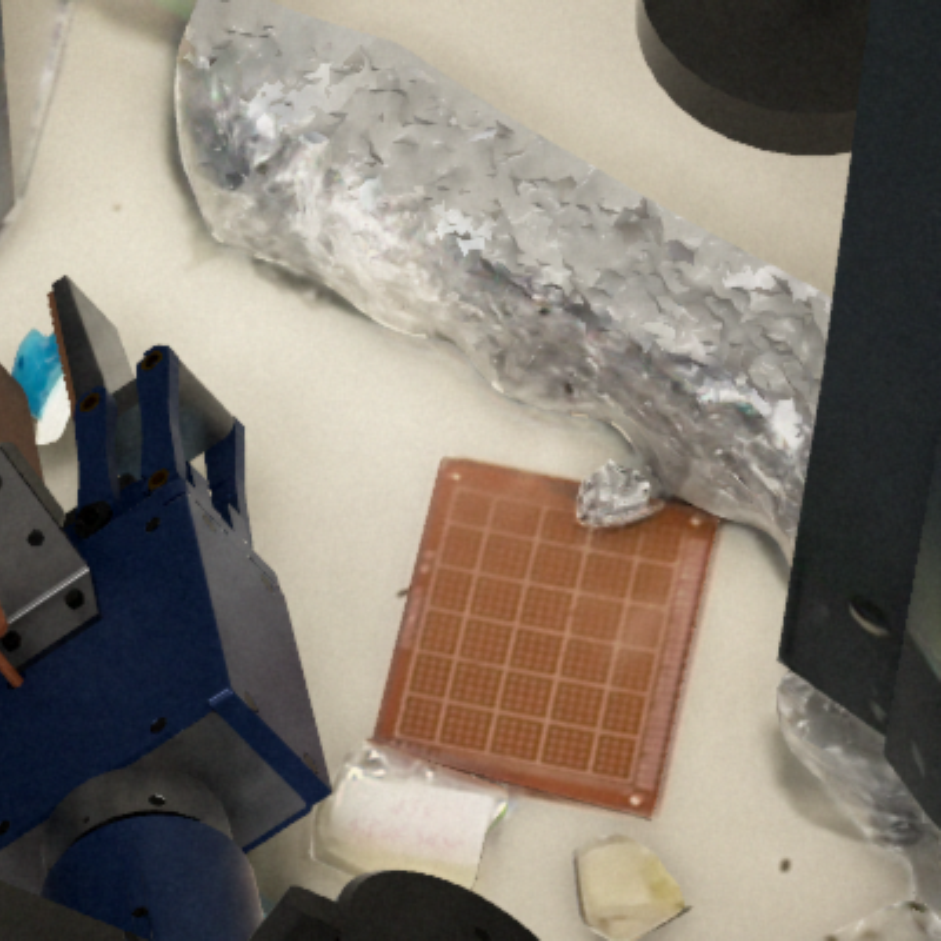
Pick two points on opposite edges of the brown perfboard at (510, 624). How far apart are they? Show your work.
True size ≈ 7.1 cm
Endpoints: (407, 599), (686, 667)
Size in the image = sqrt((686 - 407)^2 + (667 - 599)^2) = 287 px
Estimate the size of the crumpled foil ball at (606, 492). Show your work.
True size ≈ 1.9 cm
Endpoints: (576, 503), (646, 480)
Size in the image = sqrt((646 - 576)^2 + (503 - 480)^2) = 74 px
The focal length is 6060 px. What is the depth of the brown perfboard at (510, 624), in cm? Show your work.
Distance from the camera = focal length * true size / size in the image = 6060 * 7.1 / 287 = 149.9 cm
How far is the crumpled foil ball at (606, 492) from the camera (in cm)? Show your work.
Distance from the camera = focal length * true size / size in the image = 6060 * 1.9 / 74 = 155.6 cm
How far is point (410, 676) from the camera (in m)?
1.495
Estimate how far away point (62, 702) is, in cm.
135.7
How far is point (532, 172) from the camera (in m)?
1.509
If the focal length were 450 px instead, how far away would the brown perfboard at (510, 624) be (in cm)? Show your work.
Distance from the camera = focal length * true size / size in the image = 450 * 7.1 / 287 = 11.1 cm
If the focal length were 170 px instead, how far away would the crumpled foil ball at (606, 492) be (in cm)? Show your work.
Distance from the camera = focal length * true size / size in the image = 170 * 1.9 / 74 = 4.4 cm
